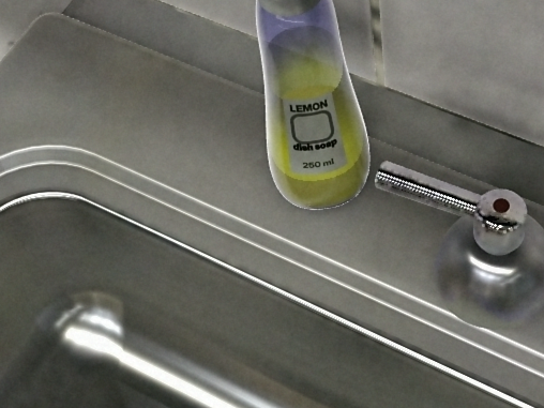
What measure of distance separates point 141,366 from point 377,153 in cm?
20.8

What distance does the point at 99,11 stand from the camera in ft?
2.171

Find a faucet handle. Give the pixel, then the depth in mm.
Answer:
[504, 223], 475 mm

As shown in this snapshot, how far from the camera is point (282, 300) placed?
55.6 cm

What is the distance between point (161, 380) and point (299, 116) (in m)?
0.235

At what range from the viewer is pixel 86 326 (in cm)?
68.4

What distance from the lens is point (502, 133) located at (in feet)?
1.899

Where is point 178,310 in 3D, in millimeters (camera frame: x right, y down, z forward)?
(-55, 63, 647)

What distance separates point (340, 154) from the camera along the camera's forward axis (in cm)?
52.6

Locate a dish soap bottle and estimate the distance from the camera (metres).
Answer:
[323,132], 0.512 metres

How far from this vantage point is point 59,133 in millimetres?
613

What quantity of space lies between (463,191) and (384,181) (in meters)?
0.035

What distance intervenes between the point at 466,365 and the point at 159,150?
20.2 centimetres

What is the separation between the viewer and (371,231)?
1.819 feet

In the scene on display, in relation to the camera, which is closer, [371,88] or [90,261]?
[371,88]

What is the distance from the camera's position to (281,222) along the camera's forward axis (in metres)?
0.564

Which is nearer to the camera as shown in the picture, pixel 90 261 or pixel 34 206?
pixel 34 206

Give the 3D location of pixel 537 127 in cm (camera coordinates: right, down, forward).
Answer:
(13.4, -3.8, 55.7)
